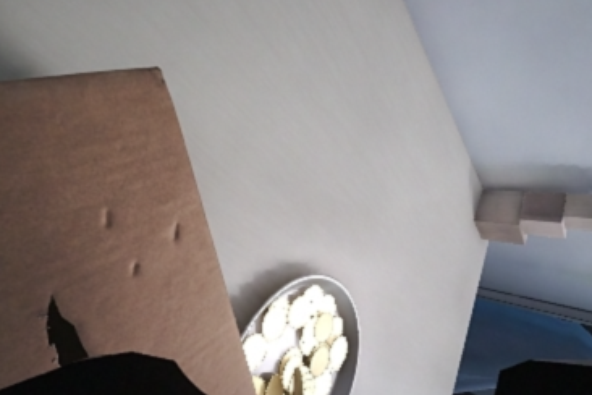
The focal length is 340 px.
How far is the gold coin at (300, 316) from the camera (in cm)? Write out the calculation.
Real size: about 3.4 cm
Edges: (300, 296), (300, 328)
Size in pixels = 328 - 296 = 32 px
Distance from the camera = focal length * real size / size in pixels = 340 * 3.4 / 32 = 36.1 cm
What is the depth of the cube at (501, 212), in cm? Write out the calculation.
Real size: about 10.8 cm
Edges: (500, 242), (502, 191)
Size in pixels = sqrt((502 - 500)^2 + (242 - 191)^2) = 51 px
Distance from the camera = focal length * real size / size in pixels = 340 * 10.8 / 51 = 72.0 cm
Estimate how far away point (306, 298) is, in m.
0.35
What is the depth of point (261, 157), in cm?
31.0
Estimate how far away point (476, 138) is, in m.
0.63
